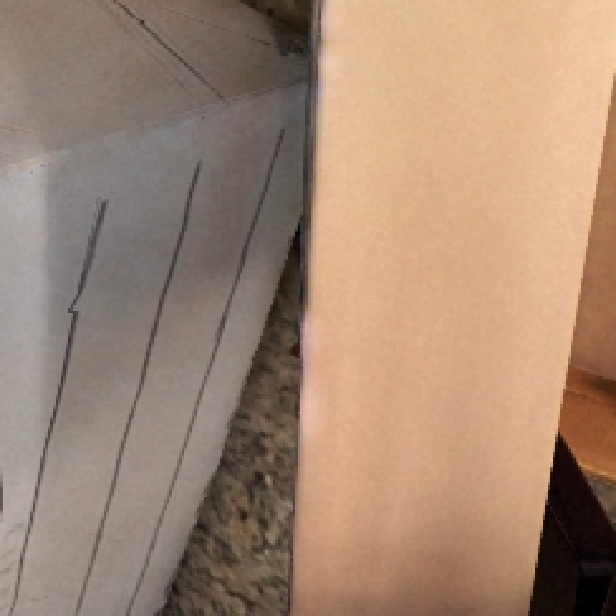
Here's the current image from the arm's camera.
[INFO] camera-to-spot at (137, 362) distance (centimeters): 32.8
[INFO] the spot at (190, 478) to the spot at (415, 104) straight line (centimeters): 35.1
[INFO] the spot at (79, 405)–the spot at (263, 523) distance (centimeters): 15.6
